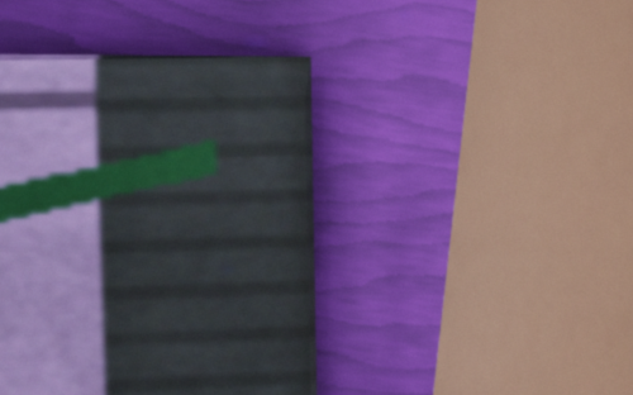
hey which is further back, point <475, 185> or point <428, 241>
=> point <475, 185>
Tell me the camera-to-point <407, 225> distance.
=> 17.5 cm
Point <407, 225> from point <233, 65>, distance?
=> 3.9 cm
